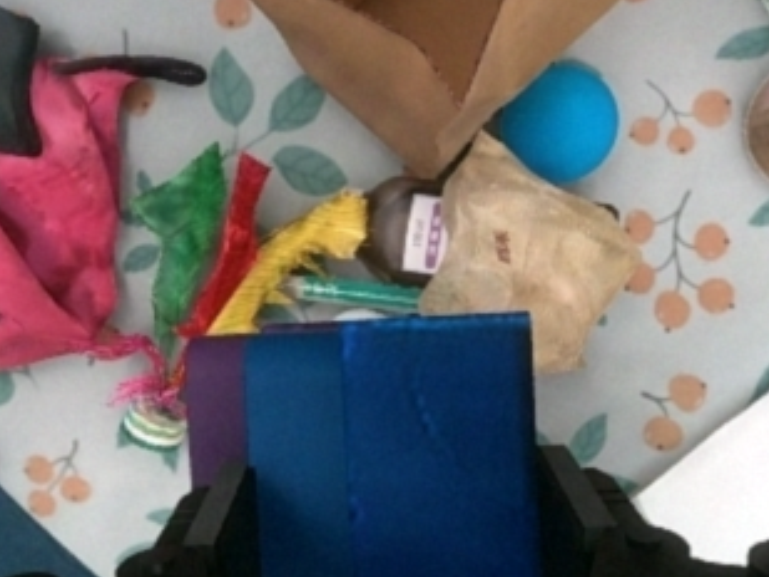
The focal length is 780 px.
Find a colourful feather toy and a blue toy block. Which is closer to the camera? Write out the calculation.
Colourful feather toy: pixel (155, 421), depth ≈ 46.0 cm
Blue toy block: pixel (359, 421), depth ≈ 14.4 cm
Comparison: 14.4 < 46.0
Closer to the camera: blue toy block
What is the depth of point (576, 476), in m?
0.134
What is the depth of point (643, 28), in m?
0.443
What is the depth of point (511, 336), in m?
0.143
